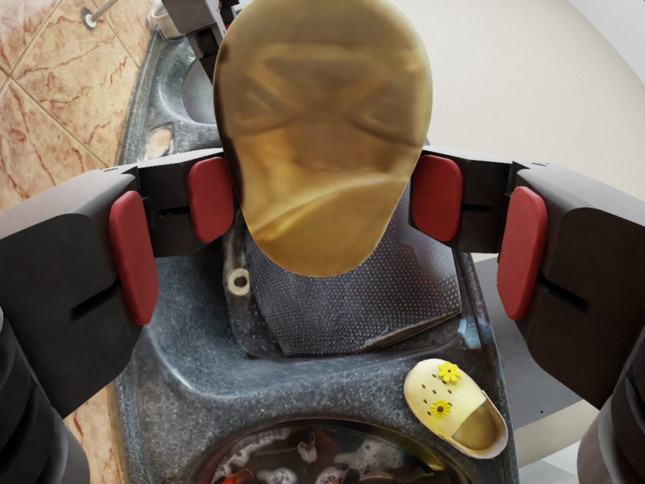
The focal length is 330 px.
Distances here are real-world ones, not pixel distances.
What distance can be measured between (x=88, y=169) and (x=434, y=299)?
1.968 feet

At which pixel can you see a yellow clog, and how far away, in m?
[457, 396], 0.344 m

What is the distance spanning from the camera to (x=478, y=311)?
16.34 inches

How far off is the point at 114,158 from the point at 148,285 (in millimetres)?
618

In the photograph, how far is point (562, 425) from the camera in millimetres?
996

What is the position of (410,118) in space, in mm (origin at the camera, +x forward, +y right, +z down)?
(111, 32, -45)

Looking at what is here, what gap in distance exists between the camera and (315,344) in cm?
50.9

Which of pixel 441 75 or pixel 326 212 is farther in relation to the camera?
pixel 441 75

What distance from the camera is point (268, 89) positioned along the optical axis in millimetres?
111

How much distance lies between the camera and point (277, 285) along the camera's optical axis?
60.5 cm

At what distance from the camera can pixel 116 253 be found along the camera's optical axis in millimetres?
66

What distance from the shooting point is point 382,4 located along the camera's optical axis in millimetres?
86

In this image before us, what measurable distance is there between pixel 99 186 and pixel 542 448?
159.7 centimetres

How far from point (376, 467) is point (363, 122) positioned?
1.676 feet

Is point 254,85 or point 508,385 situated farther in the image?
point 508,385

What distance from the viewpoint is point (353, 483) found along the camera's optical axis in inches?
16.78

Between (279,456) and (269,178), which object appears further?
(279,456)

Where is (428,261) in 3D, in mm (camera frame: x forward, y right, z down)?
(456, 150, 27)
